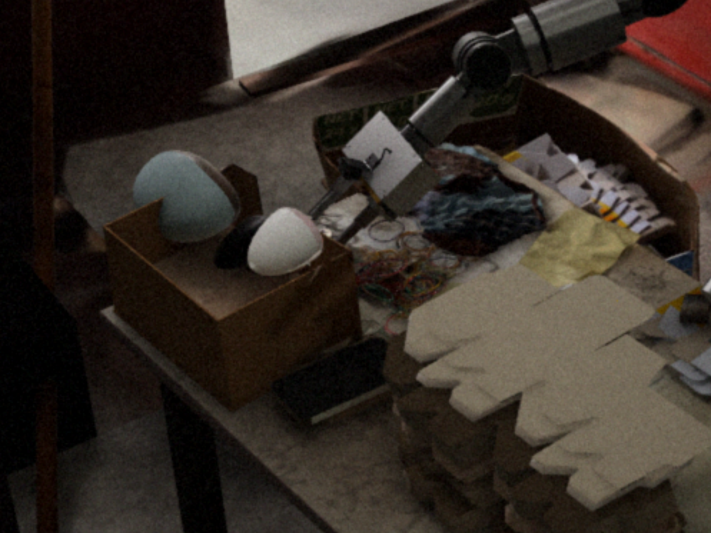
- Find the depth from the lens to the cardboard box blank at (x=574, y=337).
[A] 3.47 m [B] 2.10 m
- B
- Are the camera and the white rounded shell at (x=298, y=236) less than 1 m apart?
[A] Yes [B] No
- B
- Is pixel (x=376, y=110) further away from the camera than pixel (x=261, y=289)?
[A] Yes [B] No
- A
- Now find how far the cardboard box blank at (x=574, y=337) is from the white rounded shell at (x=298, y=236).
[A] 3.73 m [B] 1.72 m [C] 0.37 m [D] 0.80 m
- C
